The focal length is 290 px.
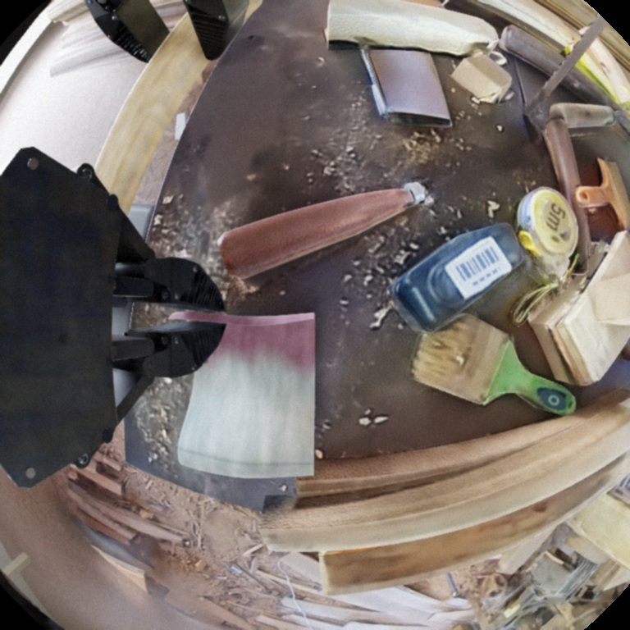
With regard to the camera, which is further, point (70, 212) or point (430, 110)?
point (430, 110)

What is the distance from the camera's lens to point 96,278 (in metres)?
0.06

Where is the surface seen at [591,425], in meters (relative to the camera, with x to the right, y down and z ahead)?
(0.254, 0.101, 0.160)

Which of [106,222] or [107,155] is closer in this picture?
[106,222]

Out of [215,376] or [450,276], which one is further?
[215,376]

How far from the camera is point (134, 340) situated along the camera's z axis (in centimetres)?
9.5

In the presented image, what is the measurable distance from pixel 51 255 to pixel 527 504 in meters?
0.29

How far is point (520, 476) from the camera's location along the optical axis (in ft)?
0.47

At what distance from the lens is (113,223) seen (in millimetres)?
68

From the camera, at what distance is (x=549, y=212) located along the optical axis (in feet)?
0.56

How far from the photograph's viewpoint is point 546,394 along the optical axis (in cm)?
19.2

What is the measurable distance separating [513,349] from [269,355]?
192 millimetres

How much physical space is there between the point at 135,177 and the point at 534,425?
0.36 metres

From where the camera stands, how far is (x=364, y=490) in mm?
171

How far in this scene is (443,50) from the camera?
18.1cm

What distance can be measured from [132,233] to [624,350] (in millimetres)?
454

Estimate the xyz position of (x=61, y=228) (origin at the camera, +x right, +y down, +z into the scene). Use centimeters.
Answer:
(-6.4, -2.2, 4.9)
